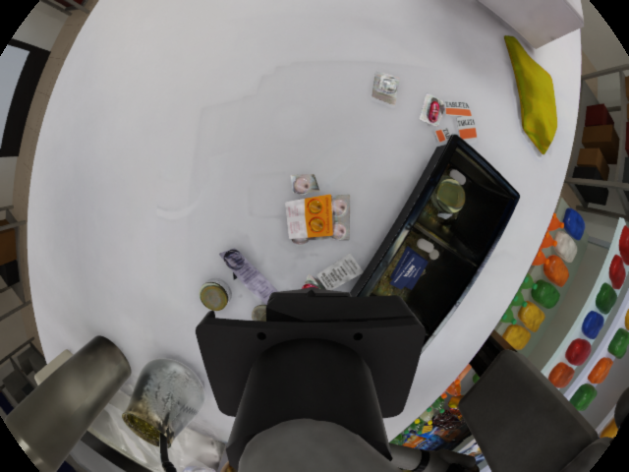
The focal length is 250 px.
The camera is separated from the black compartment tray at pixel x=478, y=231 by 18 centimeters.
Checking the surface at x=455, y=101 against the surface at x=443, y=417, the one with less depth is the surface at x=455, y=101.
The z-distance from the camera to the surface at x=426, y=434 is 122 centimeters.
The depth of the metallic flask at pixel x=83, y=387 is 15 centimeters.
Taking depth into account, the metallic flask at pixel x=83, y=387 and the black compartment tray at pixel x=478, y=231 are 42 centimeters apart.
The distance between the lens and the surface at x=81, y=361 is 17 centimeters.
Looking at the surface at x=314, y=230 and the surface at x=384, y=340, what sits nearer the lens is the surface at x=384, y=340.
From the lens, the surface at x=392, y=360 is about 10 centimeters away.
